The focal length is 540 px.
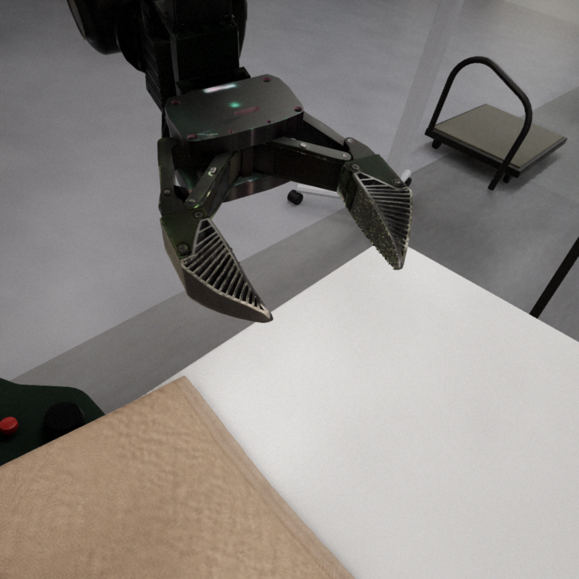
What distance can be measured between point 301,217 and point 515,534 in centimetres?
187.4

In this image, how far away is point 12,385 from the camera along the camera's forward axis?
3.153ft

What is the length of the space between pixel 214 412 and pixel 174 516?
0.086m

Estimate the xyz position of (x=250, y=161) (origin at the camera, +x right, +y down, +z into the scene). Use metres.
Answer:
(-0.025, -0.081, 0.340)

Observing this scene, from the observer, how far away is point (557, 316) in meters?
2.008

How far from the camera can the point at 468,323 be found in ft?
1.913

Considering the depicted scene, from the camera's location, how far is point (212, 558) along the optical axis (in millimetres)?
340

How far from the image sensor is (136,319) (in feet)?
5.221

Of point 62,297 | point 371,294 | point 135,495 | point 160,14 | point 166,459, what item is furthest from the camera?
point 62,297

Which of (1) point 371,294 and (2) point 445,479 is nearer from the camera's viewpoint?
(2) point 445,479

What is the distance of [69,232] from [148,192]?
39.6 centimetres

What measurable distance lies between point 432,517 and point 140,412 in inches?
9.10

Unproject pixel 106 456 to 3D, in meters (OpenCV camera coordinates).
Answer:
(-0.128, 0.117, 0.376)

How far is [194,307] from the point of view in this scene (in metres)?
1.677

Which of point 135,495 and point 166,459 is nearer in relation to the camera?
point 135,495

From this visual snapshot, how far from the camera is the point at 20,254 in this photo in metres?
1.714

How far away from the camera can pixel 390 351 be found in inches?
20.75

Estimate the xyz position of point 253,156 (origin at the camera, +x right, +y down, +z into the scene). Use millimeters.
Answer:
(-23, -84, 338)

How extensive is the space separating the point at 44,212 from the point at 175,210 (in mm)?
1822

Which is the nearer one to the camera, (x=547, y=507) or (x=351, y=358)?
(x=547, y=507)

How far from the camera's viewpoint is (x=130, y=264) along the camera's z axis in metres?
1.775

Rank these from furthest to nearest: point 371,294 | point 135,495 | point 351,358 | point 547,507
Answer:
point 371,294
point 351,358
point 547,507
point 135,495

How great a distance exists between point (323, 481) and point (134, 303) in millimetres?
1337
